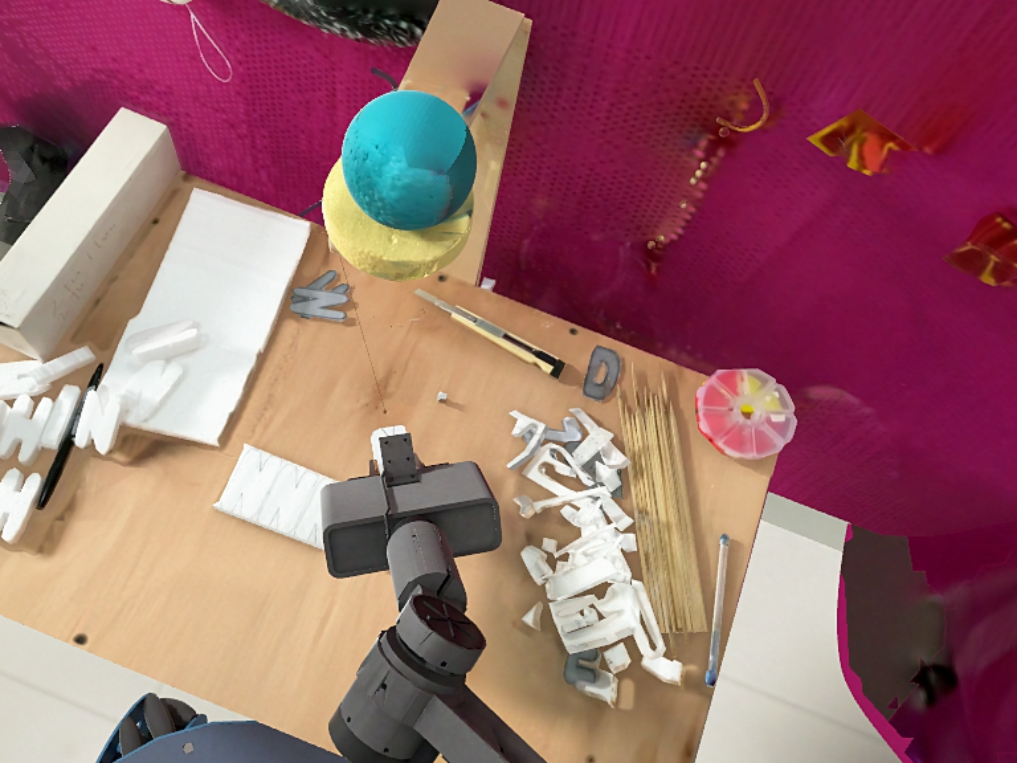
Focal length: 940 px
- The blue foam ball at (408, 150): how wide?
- Approximately 8.0 cm.
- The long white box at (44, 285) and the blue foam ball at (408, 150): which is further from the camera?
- Probably the long white box.
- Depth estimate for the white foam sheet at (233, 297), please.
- Close to 96.0 cm.
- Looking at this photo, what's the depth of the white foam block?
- The camera is 87.8 cm from the white foam block.
